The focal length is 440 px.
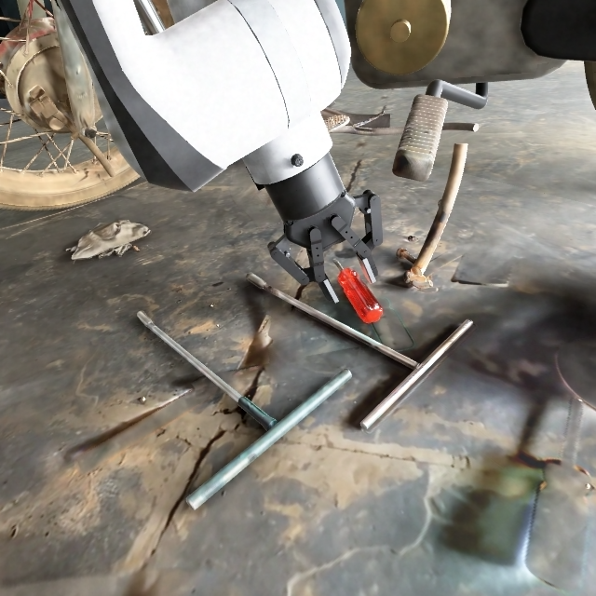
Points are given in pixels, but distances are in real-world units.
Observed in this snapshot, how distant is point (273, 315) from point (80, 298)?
0.307 m

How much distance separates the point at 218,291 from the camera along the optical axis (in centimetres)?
62.5

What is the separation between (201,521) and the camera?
1.149 feet

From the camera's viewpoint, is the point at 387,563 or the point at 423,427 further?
the point at 423,427

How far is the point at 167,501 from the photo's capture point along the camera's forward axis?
0.368 meters

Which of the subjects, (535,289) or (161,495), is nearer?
(161,495)

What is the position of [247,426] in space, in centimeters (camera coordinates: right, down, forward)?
(-4.9, 12.3, 42.3)

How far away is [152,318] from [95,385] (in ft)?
0.404

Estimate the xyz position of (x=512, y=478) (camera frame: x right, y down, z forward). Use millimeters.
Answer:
(170, 142, 349)

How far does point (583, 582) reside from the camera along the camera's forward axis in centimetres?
28.6

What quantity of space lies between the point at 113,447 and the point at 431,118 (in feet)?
1.530

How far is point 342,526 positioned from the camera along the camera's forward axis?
0.334 metres

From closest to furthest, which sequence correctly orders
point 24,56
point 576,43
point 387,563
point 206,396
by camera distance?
point 387,563 → point 206,396 → point 576,43 → point 24,56

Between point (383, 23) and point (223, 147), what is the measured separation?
36.1cm

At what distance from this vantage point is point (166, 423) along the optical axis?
43.8 cm

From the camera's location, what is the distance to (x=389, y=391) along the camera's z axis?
1.433ft

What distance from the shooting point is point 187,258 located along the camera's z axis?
0.720 m

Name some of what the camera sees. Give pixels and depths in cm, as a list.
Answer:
- red screwdriver [363,303]: 51.6 cm
- crumpled rag [116,236]: 77.5 cm
